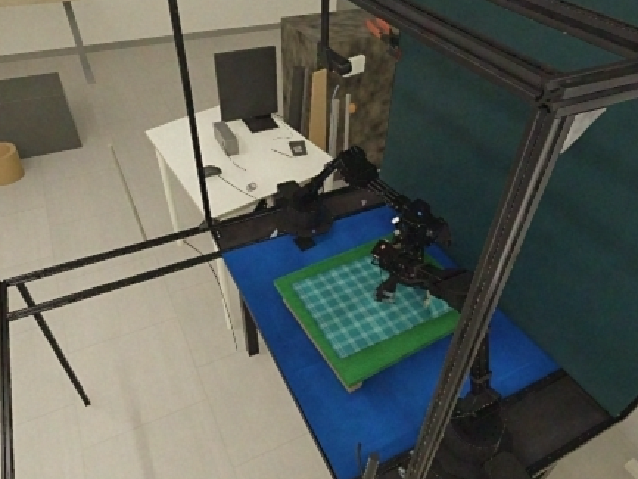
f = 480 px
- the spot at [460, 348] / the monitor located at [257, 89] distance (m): 2.06
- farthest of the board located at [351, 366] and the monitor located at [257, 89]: monitor
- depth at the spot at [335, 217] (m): 1.80
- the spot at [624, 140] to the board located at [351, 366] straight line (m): 0.81
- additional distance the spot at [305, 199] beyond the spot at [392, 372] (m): 0.37
